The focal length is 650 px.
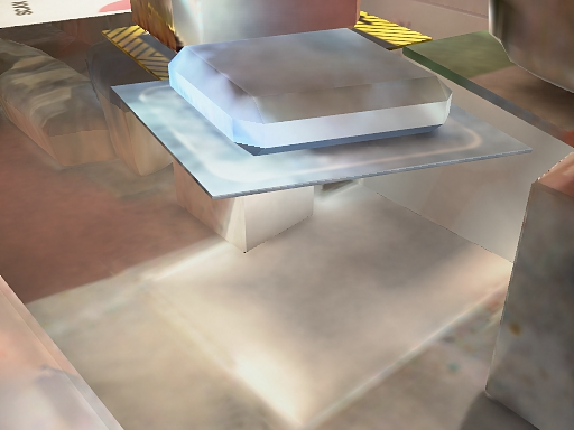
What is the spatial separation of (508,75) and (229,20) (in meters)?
0.10

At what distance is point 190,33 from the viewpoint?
0.24 metres

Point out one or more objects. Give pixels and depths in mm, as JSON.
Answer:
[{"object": "pale pack", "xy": [333, 106], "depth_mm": 182}]

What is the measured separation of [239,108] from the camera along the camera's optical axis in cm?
17.9

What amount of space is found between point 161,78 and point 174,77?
0.03 metres

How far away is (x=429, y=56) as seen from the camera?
255 millimetres

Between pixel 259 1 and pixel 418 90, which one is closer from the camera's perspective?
pixel 418 90

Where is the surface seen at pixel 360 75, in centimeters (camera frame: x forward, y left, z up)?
(19.1, -2.1, 4.1)

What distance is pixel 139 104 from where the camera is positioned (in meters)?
0.22

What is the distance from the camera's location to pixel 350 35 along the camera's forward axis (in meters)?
0.22

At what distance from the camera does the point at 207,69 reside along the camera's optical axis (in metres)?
0.20

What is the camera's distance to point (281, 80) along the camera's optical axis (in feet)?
0.62

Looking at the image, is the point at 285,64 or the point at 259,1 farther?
the point at 259,1

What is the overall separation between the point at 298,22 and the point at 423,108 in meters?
0.09

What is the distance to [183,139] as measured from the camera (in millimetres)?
196

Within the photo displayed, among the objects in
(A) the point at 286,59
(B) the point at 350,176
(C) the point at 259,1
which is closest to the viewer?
(B) the point at 350,176

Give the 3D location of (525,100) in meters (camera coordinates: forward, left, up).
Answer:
(0.218, -0.080, 0.038)
